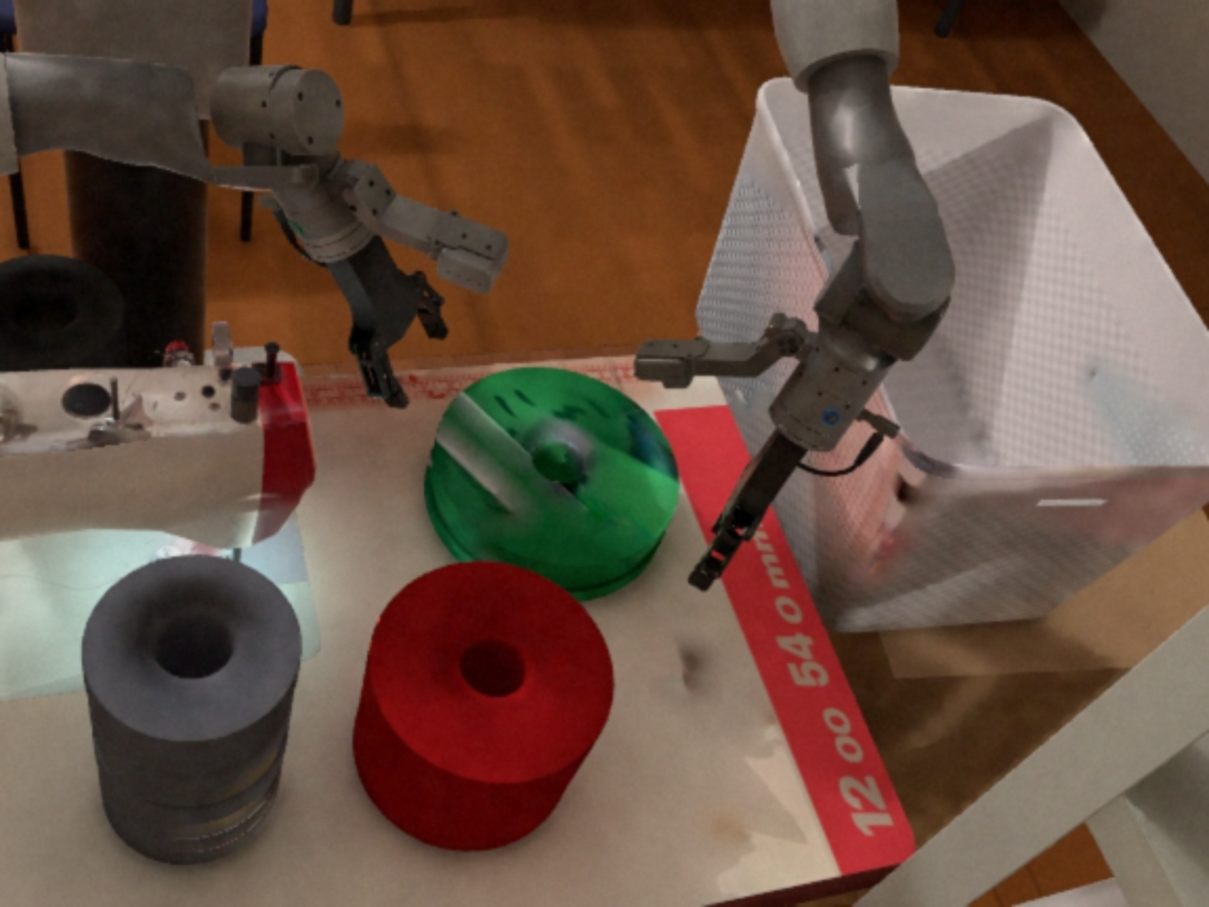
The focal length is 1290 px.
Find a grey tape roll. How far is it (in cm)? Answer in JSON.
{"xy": [179, 654], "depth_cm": 82.5}
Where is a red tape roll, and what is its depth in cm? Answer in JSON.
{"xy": [523, 710], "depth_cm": 87.4}
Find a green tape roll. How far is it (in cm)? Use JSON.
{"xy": [496, 441], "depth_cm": 110.3}
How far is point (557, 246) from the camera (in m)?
2.53
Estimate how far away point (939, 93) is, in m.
1.31
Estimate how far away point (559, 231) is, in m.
2.56
